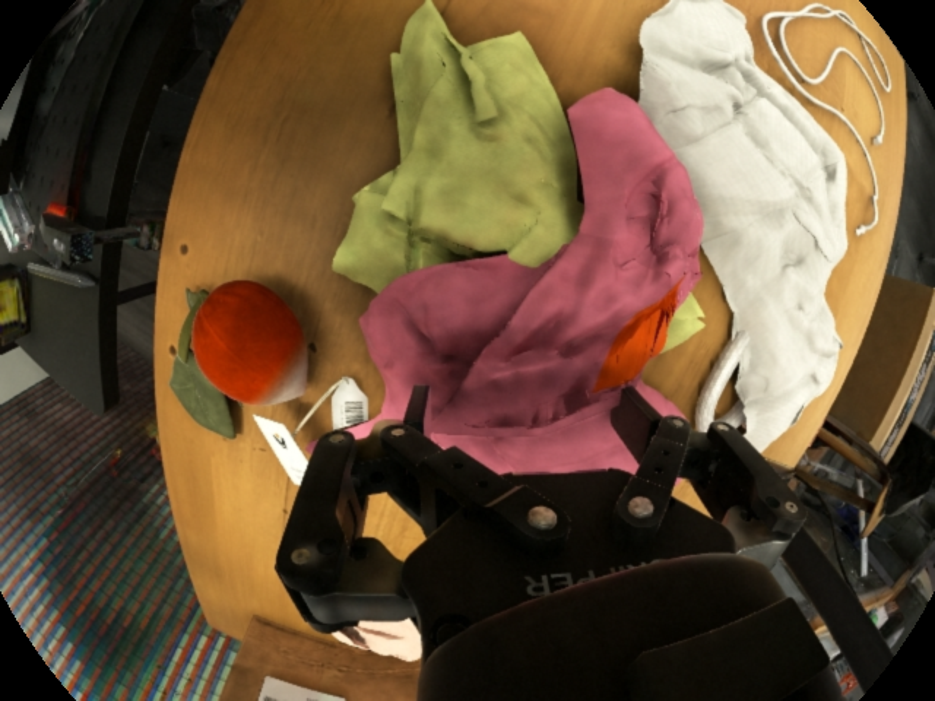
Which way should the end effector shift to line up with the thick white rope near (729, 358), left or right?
Right
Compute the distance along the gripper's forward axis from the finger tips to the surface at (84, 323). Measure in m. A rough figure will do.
0.02m
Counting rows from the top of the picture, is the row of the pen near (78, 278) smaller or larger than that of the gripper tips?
Smaller
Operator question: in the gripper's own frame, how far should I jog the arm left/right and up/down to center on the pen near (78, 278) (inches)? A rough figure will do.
12in to the left, 3in up
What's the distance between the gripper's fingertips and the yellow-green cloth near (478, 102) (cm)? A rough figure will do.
14cm
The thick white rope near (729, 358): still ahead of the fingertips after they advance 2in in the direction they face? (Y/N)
N
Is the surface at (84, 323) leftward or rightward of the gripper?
Left
